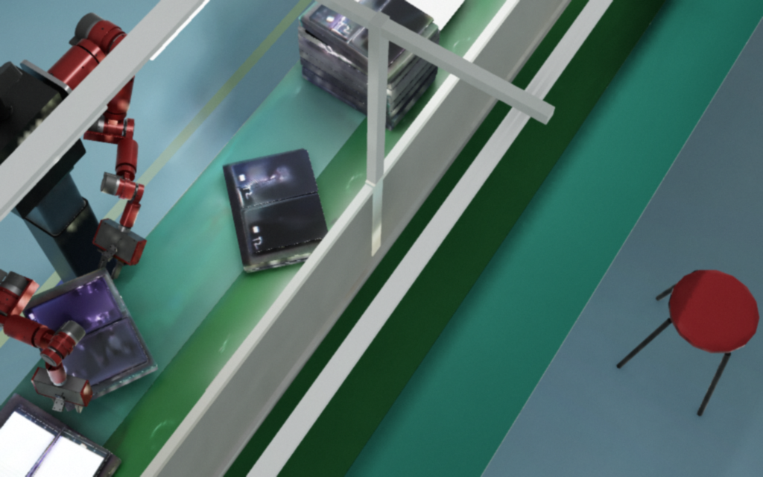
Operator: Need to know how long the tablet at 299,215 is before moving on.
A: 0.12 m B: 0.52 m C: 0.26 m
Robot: C: 0.26 m
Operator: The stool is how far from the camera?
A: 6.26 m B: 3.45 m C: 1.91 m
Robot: B: 3.45 m
